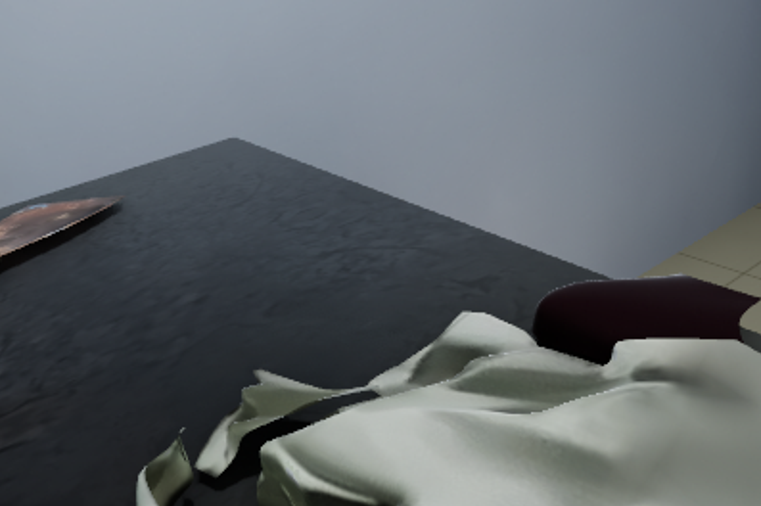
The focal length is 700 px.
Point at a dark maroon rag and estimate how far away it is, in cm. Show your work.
Location: (589, 313)
Edge pixels: (531, 326), (749, 308)
Size in pixels = sqrt((749 - 531)^2 + (326 - 308)^2) = 219 px
Physical size ≈ 8.1 cm
Depth = focal length * physical size / size in pixels = 700 * 8.1 / 219 = 25.9 cm
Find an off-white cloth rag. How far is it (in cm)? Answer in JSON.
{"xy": [434, 501], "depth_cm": 17.3}
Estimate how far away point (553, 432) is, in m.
0.19
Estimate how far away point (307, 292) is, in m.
0.33
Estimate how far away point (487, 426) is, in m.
0.19
